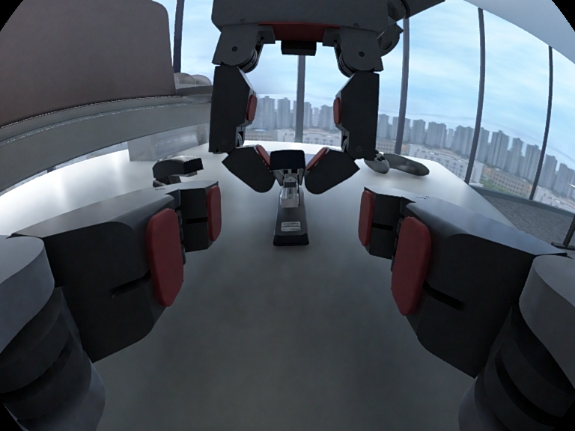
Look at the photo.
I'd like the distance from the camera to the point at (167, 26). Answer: 10.9 inches
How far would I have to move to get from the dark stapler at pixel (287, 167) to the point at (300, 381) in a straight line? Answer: 5.8 inches
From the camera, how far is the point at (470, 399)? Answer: 1.2 inches
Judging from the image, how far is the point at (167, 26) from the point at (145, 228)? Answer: 16.8 inches
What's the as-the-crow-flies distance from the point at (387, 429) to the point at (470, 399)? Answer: 2.5 inches
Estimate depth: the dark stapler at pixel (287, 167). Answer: 7.1 inches
